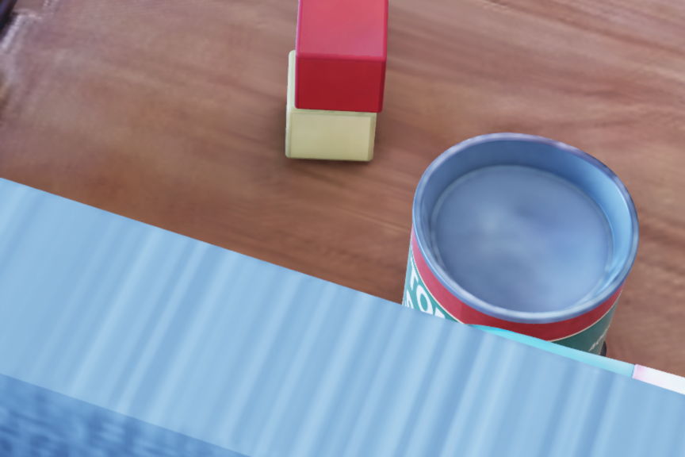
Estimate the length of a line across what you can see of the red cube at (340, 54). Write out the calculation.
Real size ≈ 3.1 cm
Edge pixels: (295, 53), (386, 56)
Size in pixels = √((386 - 295)² + (56 - 53)²) = 91 px
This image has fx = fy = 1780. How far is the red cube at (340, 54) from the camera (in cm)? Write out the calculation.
Distance = focal length · real size / size in pixels = 1780 · 3.1 / 91 = 60.6 cm
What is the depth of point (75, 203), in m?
0.246
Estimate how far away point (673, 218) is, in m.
0.639
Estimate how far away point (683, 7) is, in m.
0.699
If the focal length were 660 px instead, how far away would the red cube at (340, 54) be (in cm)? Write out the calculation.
Distance = focal length · real size / size in pixels = 660 · 3.1 / 91 = 22.5 cm
